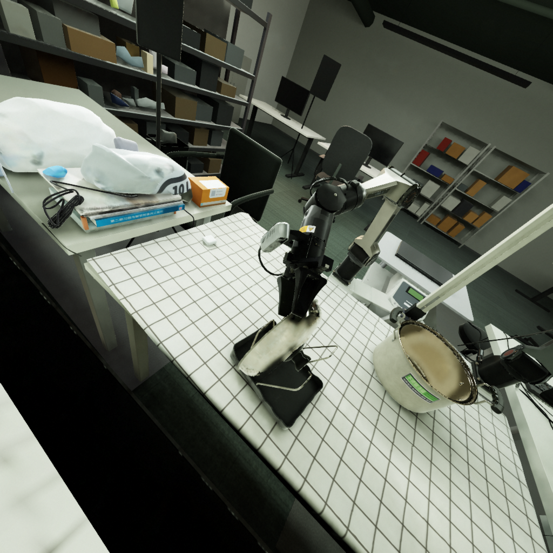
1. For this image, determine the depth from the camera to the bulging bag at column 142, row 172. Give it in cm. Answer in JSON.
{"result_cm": 60.2}
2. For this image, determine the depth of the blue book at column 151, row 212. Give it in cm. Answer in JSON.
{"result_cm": 66.1}
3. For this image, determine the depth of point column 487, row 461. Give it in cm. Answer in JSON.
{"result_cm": 55.5}
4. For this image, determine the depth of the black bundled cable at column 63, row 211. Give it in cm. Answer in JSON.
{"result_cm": 52.1}
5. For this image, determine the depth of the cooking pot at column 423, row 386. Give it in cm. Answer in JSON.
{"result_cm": 50.8}
